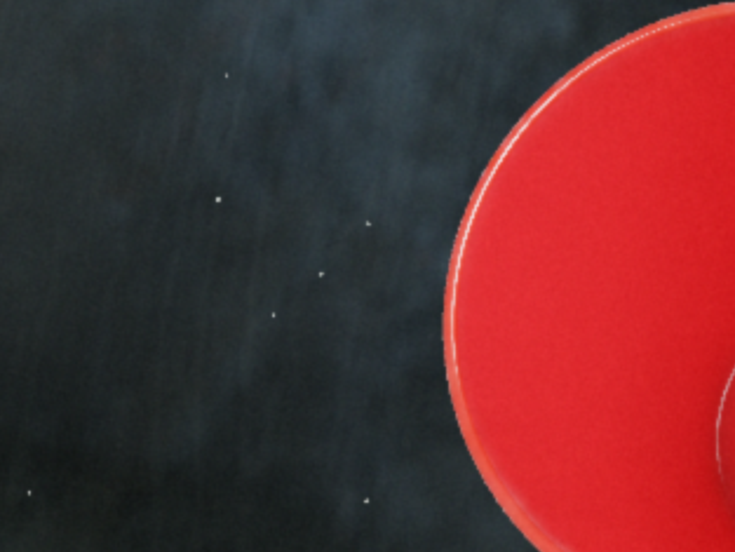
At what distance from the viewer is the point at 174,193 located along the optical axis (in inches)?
14.50

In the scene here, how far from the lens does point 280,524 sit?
1.121 feet

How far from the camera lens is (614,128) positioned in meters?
0.24

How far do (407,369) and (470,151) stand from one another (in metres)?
0.04

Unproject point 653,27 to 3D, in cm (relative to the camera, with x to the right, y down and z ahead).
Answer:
(3.6, -3.1, 22.5)

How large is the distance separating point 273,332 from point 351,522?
41mm

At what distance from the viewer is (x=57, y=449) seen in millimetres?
364

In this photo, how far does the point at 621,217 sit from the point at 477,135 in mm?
88

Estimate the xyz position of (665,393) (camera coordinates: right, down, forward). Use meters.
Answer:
(0.048, 0.019, 0.293)

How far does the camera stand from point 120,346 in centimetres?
36.4

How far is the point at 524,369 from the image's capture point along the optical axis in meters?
0.25

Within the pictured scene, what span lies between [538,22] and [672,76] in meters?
0.11

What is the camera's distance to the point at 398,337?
0.34 metres

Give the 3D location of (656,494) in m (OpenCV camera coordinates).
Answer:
(0.044, 0.033, 0.278)

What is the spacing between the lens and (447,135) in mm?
348

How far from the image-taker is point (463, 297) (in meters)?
0.23
